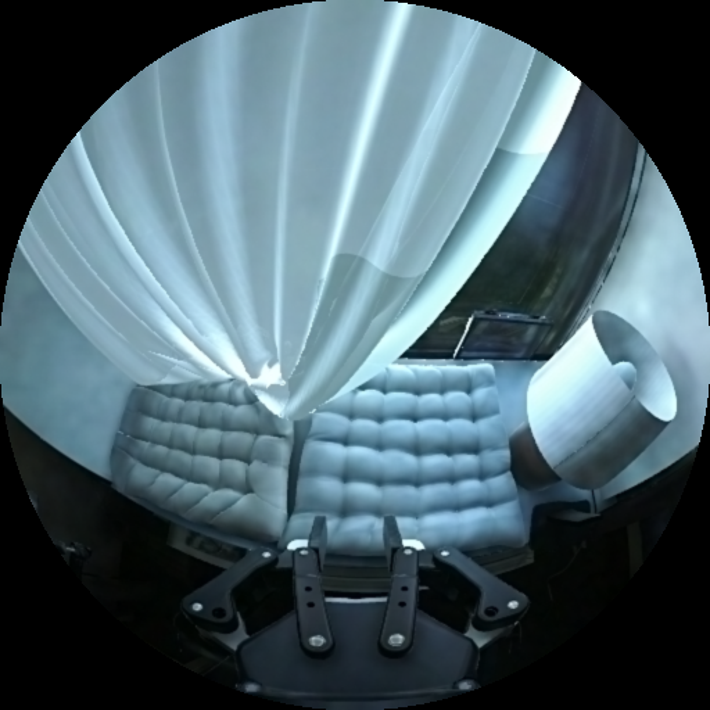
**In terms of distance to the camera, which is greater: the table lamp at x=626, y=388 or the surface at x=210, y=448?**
The surface at x=210, y=448

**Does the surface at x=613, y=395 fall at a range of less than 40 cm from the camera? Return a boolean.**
True

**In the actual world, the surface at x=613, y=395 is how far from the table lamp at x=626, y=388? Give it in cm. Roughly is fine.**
2 cm

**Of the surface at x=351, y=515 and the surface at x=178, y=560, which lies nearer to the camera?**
The surface at x=351, y=515

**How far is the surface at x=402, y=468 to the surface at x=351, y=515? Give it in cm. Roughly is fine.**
12 cm

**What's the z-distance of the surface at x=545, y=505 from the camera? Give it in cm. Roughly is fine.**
33 cm

